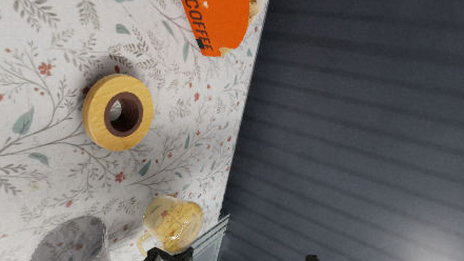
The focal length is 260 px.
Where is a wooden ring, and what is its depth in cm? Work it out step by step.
Position in the image: (130, 123)
Endpoints: (105, 148), (129, 75)
Size in pixels = √((129 - 105)² + (148 - 75)²) = 77 px
Actual size ≈ 9.7 cm
Depth = focal length × actual size / size in pixels = 260 × 9.7 / 77 = 32.8 cm
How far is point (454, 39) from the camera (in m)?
0.521
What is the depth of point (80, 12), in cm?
27.5
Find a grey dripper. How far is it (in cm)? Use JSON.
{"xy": [73, 256], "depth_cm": 33.0}
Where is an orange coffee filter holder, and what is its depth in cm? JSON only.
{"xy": [210, 4], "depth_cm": 36.5}
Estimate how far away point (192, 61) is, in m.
0.451
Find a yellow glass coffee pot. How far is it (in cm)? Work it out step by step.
Position in the image: (166, 209)
Endpoints: (142, 221), (197, 235)
Size in pixels = √((197 - 142)² + (235 - 221)²) = 57 px
Actual size ≈ 10.9 cm
Depth = focal length × actual size / size in pixels = 260 × 10.9 / 57 = 49.7 cm
